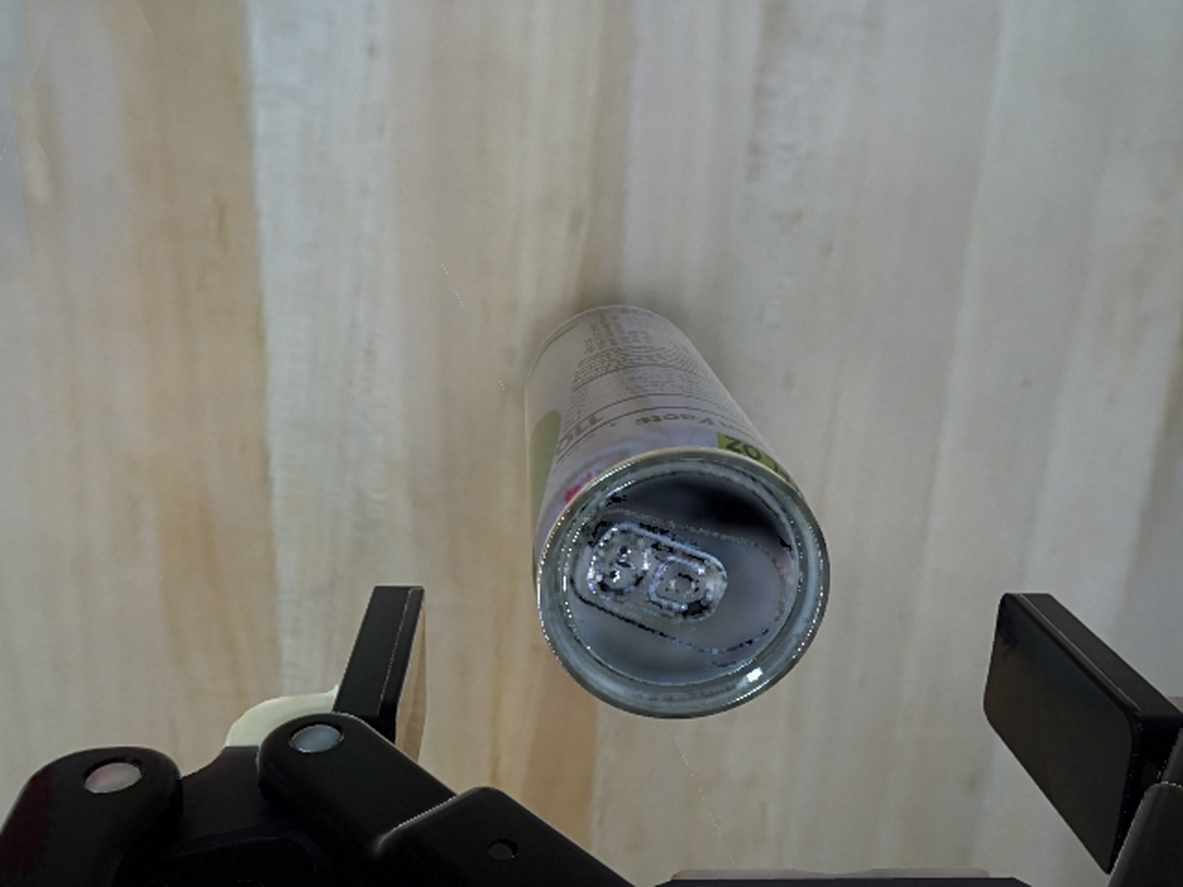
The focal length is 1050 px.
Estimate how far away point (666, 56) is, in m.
0.284
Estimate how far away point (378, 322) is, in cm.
30.0
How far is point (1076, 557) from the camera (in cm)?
33.9
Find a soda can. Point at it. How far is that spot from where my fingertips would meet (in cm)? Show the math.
Where the fingertips would meet: pixel (698, 608), depth ≈ 17.0 cm
Soda can: pixel (642, 583), depth ≈ 18.3 cm
Ahead = object depth - fingertip depth = 18.3 - 17.0 = 1.3 cm
Right of the fingertips ≈ -0.8 cm
Down from the fingertips ≈ -0.2 cm
Total distance = √(ahead² + right² + down²) = √(1.3² + (-0.8)² + (-0.2)²) = 1.5 cm
